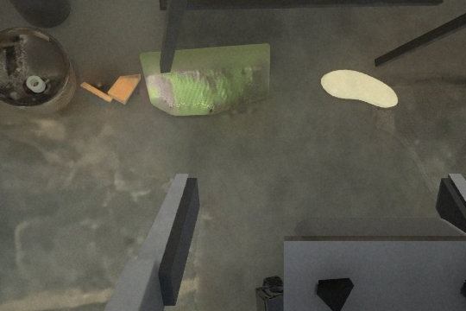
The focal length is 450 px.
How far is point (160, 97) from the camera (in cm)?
137.8
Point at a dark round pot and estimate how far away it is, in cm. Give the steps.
Pixel: (39, 72)
Edge pixels: (37, 29), (37, 113)
Size in the image = 113 − 29 = 84 px
Physical size ≈ 23.8 cm
Depth = focal length × physical size ÷ size in the image = 450 × 23.8 ÷ 84 = 127.5 cm
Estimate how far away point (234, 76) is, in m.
1.434
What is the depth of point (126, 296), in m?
0.100
